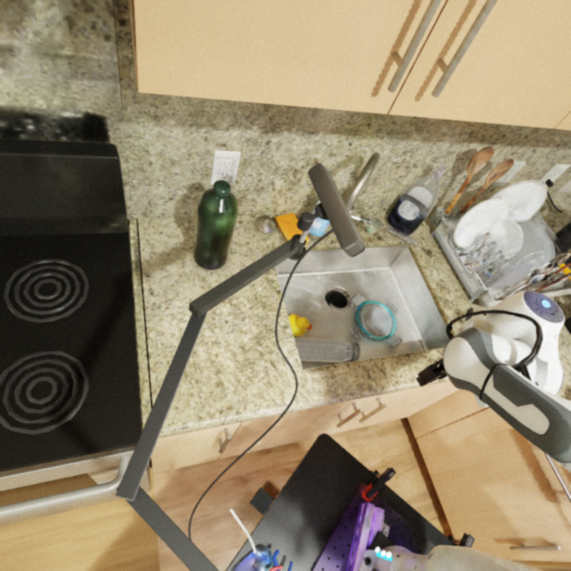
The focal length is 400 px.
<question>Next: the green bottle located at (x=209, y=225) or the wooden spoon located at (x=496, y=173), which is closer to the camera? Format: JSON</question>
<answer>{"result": "green bottle"}</answer>
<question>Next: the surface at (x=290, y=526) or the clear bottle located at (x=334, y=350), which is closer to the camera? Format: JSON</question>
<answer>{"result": "surface at (x=290, y=526)"}</answer>
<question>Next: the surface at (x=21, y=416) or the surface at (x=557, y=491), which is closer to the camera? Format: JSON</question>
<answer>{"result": "surface at (x=21, y=416)"}</answer>
